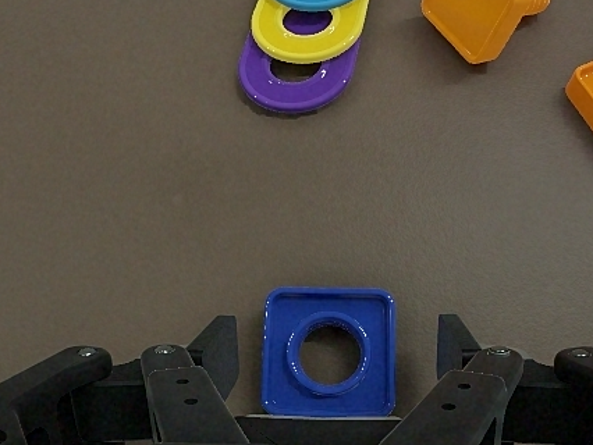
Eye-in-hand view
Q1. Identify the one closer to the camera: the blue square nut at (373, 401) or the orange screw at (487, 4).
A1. blue square nut

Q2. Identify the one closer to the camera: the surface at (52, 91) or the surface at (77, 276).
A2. surface at (77, 276)

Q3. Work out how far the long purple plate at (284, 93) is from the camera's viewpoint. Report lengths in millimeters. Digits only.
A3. 209

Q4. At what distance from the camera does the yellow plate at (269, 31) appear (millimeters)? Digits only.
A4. 218

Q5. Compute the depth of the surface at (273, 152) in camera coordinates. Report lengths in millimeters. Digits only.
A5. 205

